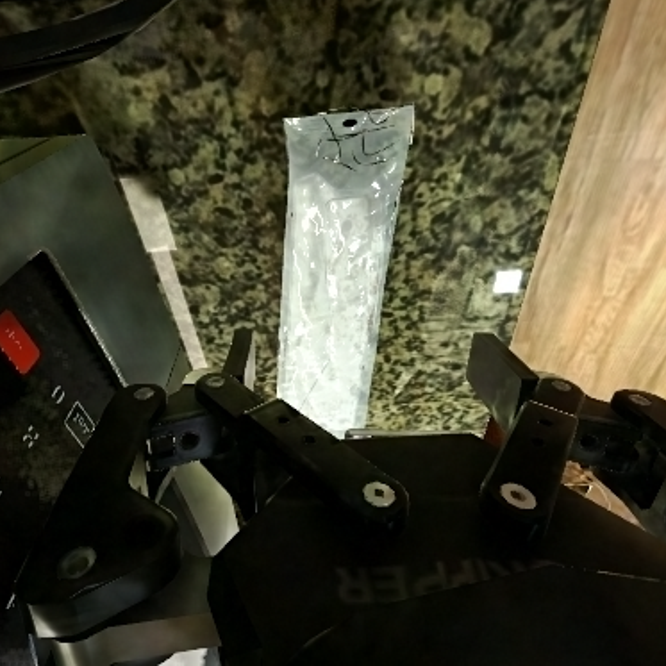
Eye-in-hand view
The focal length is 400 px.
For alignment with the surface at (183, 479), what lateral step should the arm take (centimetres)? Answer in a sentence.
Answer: The lateral shift required before the jaws line up with the surface at (183, 479) is 8.5 centimetres left.
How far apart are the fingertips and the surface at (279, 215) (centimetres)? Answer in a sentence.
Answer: From the fingertips, the distance to the surface at (279, 215) comes to 7.0 centimetres.
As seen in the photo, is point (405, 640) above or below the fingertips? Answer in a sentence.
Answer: In the photo, point (405, 640) is below the fingertips.
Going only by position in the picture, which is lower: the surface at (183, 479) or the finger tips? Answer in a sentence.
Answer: In the picture, the surface at (183, 479) appears lower than the finger tips.
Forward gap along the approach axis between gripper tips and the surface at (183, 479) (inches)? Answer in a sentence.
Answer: Projected onto the approach axis, the distance from the fingertips to the surface at (183, 479) comes to 0.2 inches.
